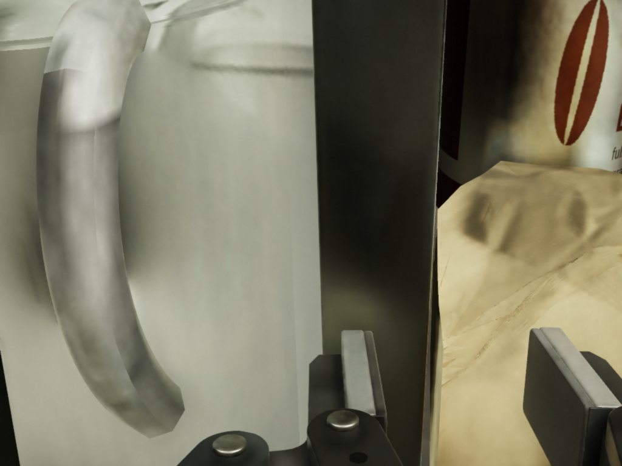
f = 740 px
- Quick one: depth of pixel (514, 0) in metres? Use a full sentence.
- Measured from the camera, pixel (514, 0) is 0.276 metres away.
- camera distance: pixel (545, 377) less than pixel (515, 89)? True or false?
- True.
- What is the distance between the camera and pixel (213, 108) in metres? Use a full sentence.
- The camera sees pixel (213, 108) at a depth of 0.232 metres.
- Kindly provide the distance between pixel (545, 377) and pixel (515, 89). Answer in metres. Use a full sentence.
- The direct distance between pixel (545, 377) and pixel (515, 89) works out to 0.168 metres.
